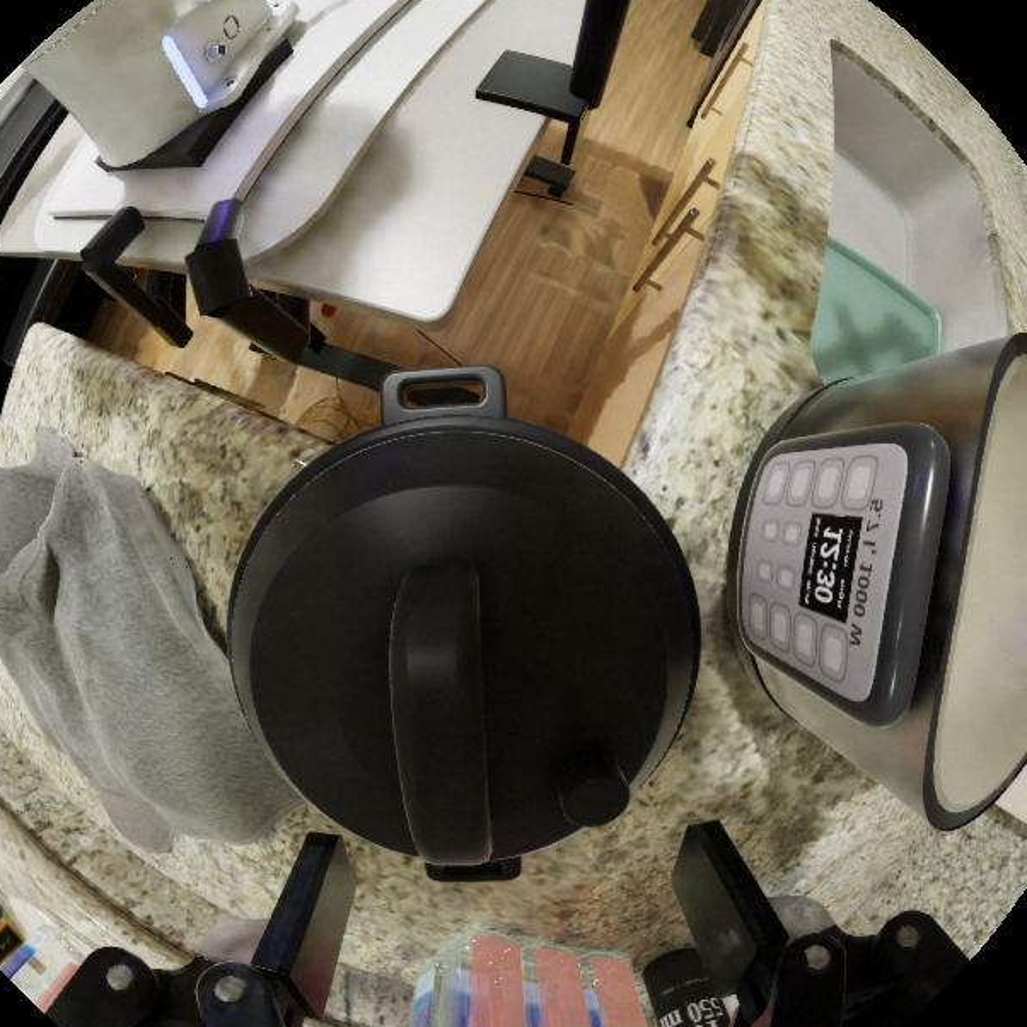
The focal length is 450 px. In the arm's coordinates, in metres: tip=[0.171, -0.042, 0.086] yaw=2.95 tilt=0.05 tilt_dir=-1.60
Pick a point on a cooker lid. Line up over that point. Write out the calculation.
Cooker lid: pixel (427, 562)
Spot straight below the gripper: (502, 689)
Gap right in the image ~ -0.030 m
Gap up in the image ~ 0.052 m
Image right, in the arm's axes = (cos(yaw), sin(yaw)) = (cos(2.95), sin(2.95)) = (-0.982, 0.190)
Image up, in the arm's axes = (-sin(yaw), cos(yaw)) = (-0.190, -0.982)
Move = gap right * image right + gap up * image up = -0.030 * (-0.982, 0.190) + 0.052 * (-0.190, -0.982) = (0.020, -0.057) m
Target = tip + move = (0.171, -0.042) + (0.020, -0.057) = (0.191, -0.099) m
Distance to move = sqrt(0.020**2 + (-0.057)**2) = 0.060 m
Lined up to begin with (within 0.02 m)? 0.060 >= 0.02, so no
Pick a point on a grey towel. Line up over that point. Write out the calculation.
Grey towel: pixel (123, 620)
Spot straight below the gripper: (502, 689)
Gap right in the image ~ -0.244 m
Gap up in the image ~ 0.003 m
Image right, in the arm's axes = (cos(yaw), sin(yaw)) = (cos(2.95), sin(2.95)) = (-0.982, 0.190)
Image up, in the arm's axes = (-sin(yaw), cos(yaw)) = (-0.190, -0.982)
Move = gap right * image right + gap up * image up = -0.244 * (-0.982, 0.190) + 0.003 * (-0.190, -0.982) = (0.239, -0.049) m
Target = tip + move = (0.171, -0.042) + (0.239, -0.049) = (0.410, -0.091) m
Distance to move = sqrt(0.239**2 + (-0.049)**2) = 0.244 m
Lined up to begin with (within 0.02 m)? 0.244 >= 0.02, so no
